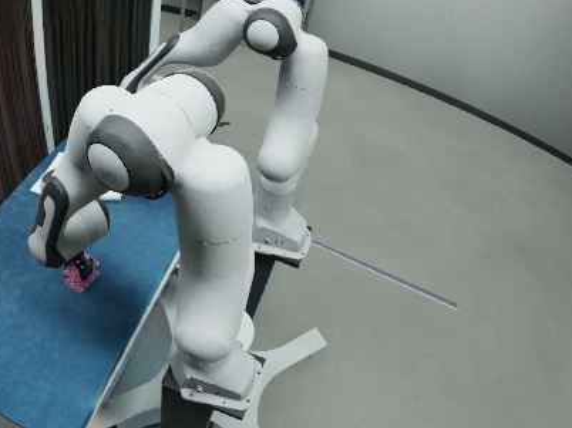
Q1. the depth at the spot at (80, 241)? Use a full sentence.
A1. The spot at (80, 241) is at a depth of 0.752 m.

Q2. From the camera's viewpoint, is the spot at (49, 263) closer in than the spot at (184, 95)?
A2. nope

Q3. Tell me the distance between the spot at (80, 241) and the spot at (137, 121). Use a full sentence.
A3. The segment joining the spot at (80, 241) and the spot at (137, 121) has a length of 0.411 m.

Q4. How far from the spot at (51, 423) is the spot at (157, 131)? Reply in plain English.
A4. Straight-line distance, the spot at (157, 131) to the spot at (51, 423): 0.738 m.

